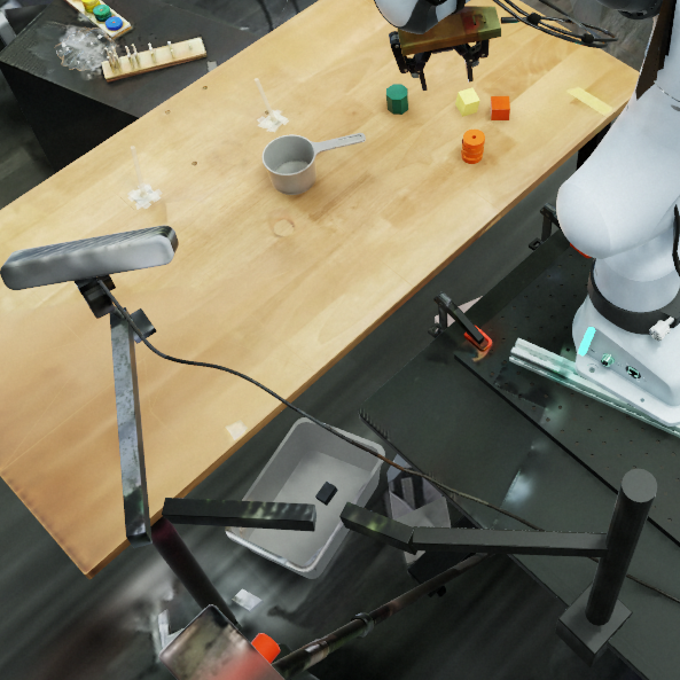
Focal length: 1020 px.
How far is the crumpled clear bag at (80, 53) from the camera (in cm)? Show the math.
True size ≈ 11.2 cm
Opposite edges: (66, 66), (106, 32)
Apparent size = √((106 − 66)² + (66 − 32)²) = 52 px
Distance = focal length × true size / apparent size = 1020 × 11.2 / 52 = 219.7 cm
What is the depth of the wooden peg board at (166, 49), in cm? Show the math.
True size ≈ 21.5 cm
Opposite edges: (102, 66), (201, 41)
Apparent size = √((201 − 102)² + (66 − 41)²) = 102 px
Distance = focal length × true size / apparent size = 1020 × 21.5 / 102 = 215.0 cm
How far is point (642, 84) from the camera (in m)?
0.982
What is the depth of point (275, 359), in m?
1.495
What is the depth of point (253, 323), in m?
1.530
